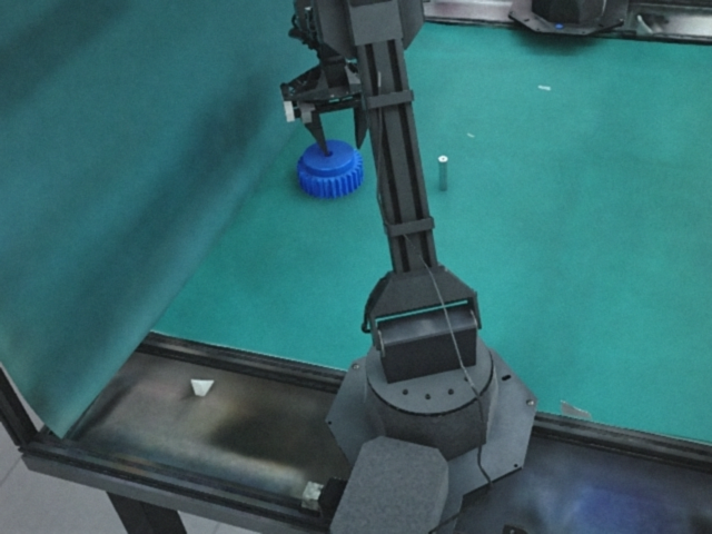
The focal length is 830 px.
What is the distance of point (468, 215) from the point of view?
45.29 inches

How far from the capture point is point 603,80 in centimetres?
137.8

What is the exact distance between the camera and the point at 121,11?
0.906 m

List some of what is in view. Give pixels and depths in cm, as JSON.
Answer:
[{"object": "blue gear", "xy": [312, 170], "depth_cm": 119.1}]

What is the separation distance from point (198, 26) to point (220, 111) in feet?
0.424

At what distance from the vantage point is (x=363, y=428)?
850 mm

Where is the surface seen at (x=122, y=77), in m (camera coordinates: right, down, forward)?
(-0.261, -0.213, 0.925)

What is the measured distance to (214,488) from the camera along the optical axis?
838mm

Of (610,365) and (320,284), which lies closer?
(610,365)

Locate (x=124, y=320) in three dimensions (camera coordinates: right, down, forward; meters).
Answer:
(-0.276, 0.064, 0.981)

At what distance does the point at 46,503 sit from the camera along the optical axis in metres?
1.725

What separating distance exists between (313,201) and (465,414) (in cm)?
51.3

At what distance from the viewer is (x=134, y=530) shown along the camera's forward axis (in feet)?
3.513

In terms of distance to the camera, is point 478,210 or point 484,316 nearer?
point 484,316

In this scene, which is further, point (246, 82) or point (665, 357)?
point (246, 82)

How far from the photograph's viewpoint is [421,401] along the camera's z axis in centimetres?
77.5

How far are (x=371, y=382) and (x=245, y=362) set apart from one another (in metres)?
0.218

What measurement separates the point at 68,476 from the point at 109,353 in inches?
5.62
